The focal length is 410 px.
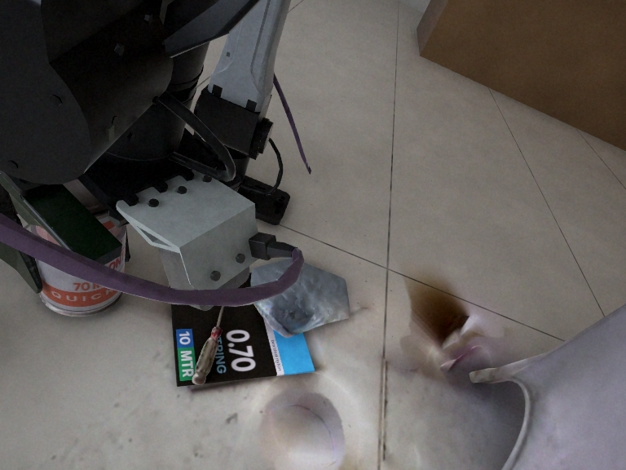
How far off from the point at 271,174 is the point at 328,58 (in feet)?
2.22

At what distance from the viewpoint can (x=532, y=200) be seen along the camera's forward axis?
0.95 m

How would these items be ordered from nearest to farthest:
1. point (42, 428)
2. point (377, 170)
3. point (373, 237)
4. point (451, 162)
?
point (42, 428) → point (373, 237) → point (377, 170) → point (451, 162)

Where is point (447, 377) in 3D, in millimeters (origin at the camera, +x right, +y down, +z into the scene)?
(155, 164, 475)

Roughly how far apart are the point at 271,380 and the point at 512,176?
86.6cm

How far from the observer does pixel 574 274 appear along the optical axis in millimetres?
764

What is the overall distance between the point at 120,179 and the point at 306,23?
4.330 ft

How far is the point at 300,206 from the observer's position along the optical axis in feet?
2.01

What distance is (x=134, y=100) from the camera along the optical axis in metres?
0.14

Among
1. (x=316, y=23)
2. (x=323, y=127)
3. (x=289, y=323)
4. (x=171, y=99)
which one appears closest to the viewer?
(x=171, y=99)

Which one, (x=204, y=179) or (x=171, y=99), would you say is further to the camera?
(x=204, y=179)

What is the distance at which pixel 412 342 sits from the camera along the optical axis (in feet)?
1.62

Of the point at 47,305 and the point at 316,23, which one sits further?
the point at 316,23

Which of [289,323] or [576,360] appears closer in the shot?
[576,360]

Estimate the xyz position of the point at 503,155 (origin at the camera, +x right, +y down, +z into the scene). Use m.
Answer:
(0.511, -0.213, 1.108)

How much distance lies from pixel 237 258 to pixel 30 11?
0.15 m

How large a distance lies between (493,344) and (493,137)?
2.709ft

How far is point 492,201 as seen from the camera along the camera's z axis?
34.30 inches

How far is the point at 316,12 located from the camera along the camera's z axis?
1521 mm

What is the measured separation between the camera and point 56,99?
116 mm

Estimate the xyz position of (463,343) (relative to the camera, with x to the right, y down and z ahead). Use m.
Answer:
(0.191, 0.137, 0.526)

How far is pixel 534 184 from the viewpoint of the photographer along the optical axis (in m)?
1.03

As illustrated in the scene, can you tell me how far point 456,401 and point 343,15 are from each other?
158.6 centimetres
